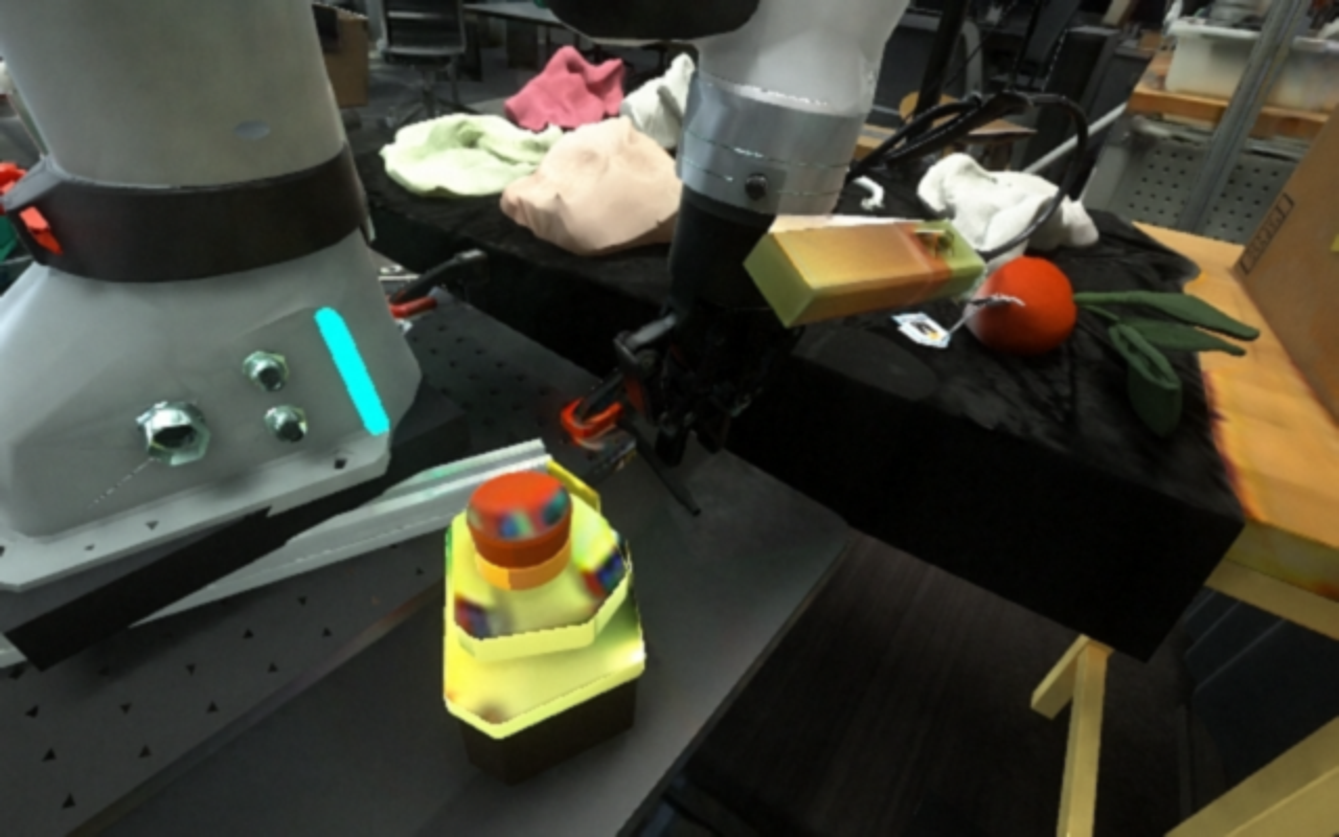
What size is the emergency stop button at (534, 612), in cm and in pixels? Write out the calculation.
True size ≈ 12.8 cm
Edge pixels: (512, 472), (558, 763)
Size in pixels = √((558 - 512)² + (763 - 472)²) = 295 px
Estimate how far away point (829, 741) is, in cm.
113.7
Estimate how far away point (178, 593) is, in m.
0.282
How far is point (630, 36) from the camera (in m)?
0.269
